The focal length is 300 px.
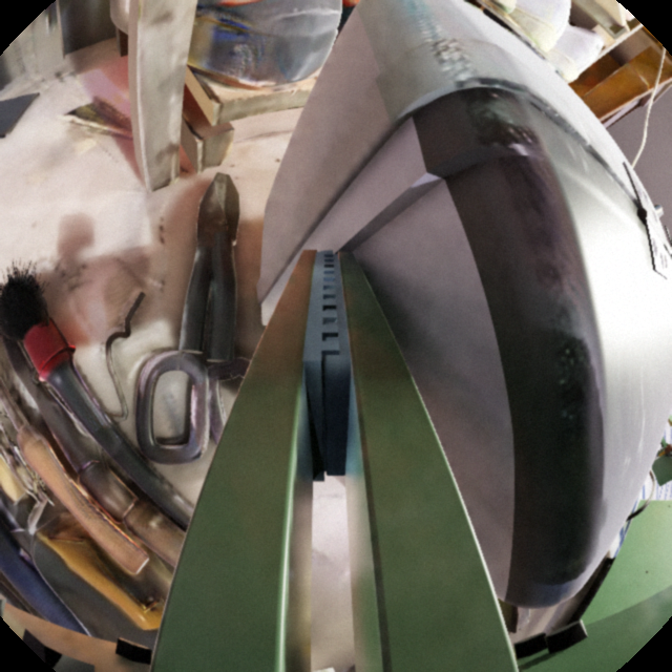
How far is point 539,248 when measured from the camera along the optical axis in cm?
3.2

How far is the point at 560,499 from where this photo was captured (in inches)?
1.29

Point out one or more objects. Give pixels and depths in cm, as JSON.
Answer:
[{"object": "bent wire", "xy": [112, 374], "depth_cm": 15.3}, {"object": "dark tin snips", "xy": [210, 271], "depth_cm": 18.6}]

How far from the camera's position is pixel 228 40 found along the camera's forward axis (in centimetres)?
11.1

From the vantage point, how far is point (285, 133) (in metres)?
0.247

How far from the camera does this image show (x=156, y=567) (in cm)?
12.7

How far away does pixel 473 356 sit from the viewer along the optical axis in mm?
44

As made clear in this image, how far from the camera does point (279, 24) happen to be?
10.4 centimetres

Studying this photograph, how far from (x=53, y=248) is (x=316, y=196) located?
0.228m

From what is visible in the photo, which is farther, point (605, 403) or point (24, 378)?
point (24, 378)

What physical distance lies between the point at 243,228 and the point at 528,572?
0.242 metres

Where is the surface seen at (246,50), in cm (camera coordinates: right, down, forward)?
(-5.4, -17.2, 11.8)

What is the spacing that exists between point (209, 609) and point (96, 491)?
7.31 inches

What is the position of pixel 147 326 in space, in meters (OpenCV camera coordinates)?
(-0.125, -0.007, 0.173)

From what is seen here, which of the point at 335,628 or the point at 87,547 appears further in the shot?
the point at 335,628

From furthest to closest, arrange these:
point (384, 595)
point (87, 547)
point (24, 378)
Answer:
point (24, 378)
point (87, 547)
point (384, 595)

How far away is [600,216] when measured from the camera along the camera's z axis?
0.125ft

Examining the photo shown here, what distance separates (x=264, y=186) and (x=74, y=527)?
28.4 cm
